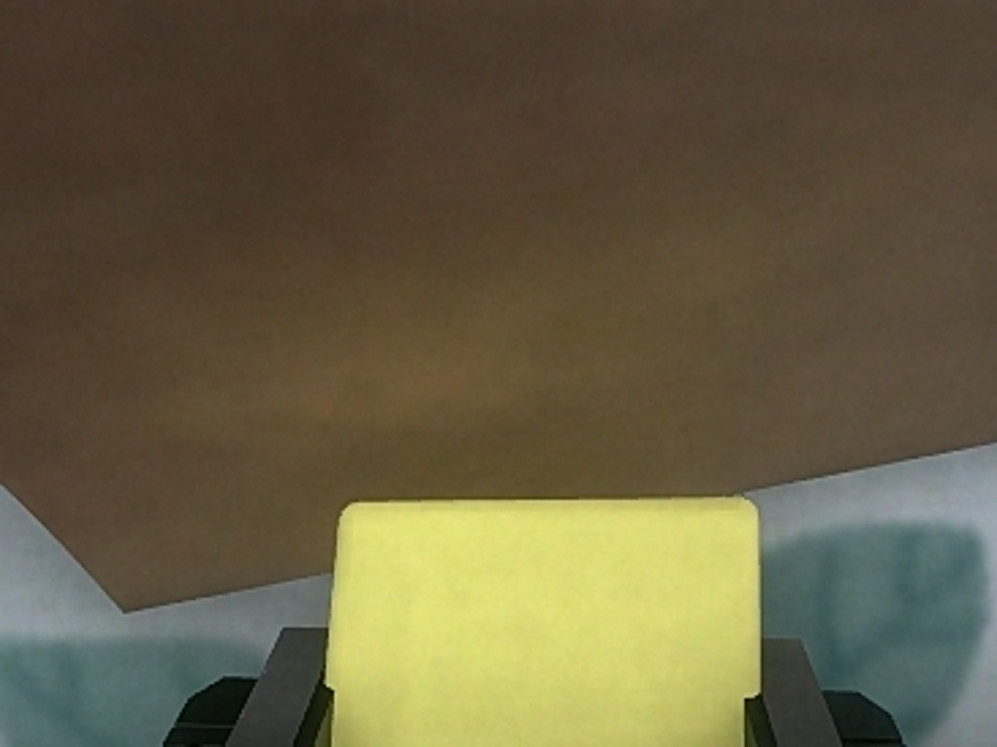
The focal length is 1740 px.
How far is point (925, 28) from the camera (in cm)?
10.0
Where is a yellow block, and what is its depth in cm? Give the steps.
Position in the image: (463, 677)
Edge pixels: (334, 713), (744, 718)
Size in pixels = √((744 − 334)² + (718 − 713)²) = 410 px
Physical size ≈ 3.3 cm
Depth = focal length × physical size / size in pixels = 1740 × 3.3 / 410 = 14.0 cm
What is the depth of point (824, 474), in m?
0.19
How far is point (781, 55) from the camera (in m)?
0.10
